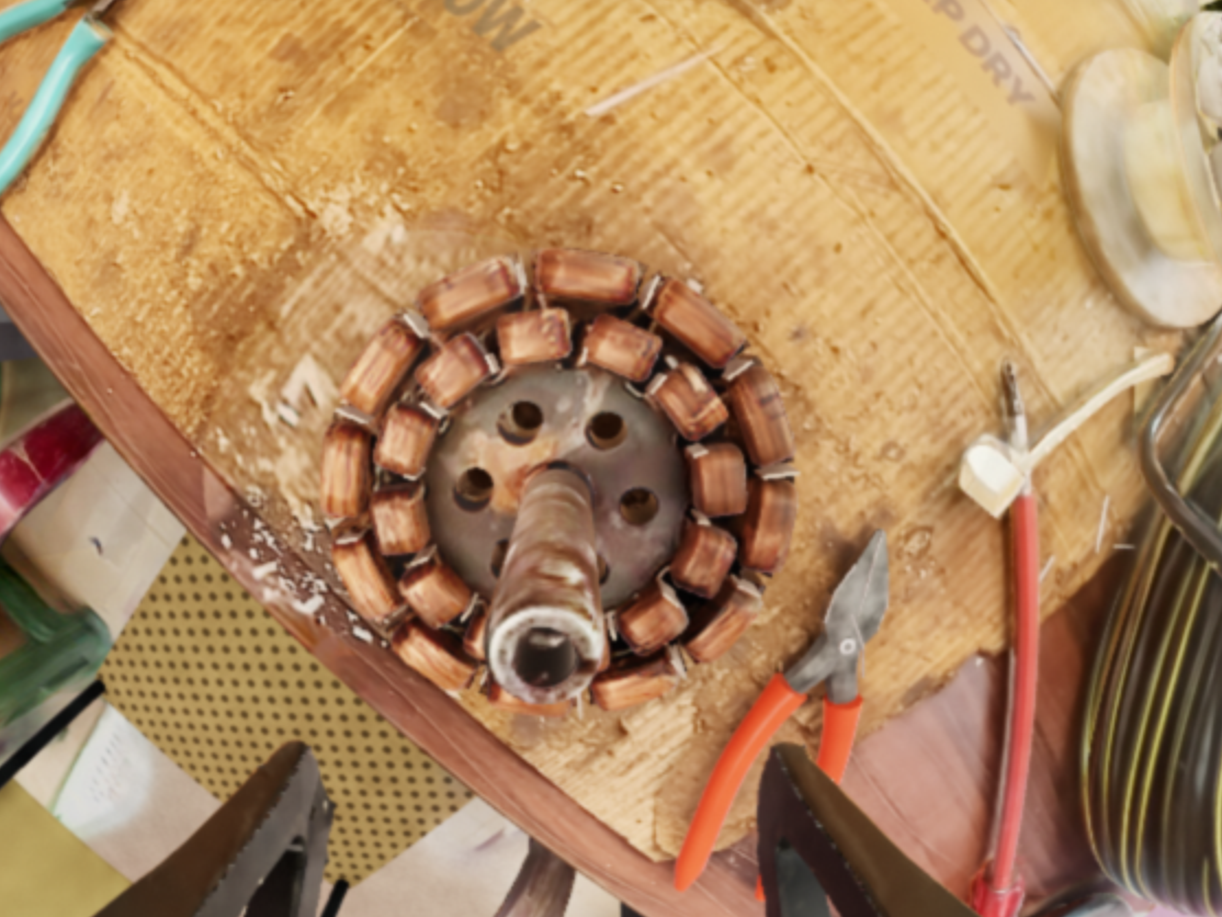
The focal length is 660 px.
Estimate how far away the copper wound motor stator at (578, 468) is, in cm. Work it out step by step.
Real span ≈ 12.6 cm
Edges: (360, 614), (751, 353)
Apparent span = √((751 − 360)² + (614 − 353)²) = 470 px
Depth = focal length × real span ÷ apparent span = 660 × 12.6 ÷ 470 = 17.7 cm
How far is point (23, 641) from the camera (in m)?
0.983
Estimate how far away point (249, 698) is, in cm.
75.8
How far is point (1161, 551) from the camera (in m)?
0.198
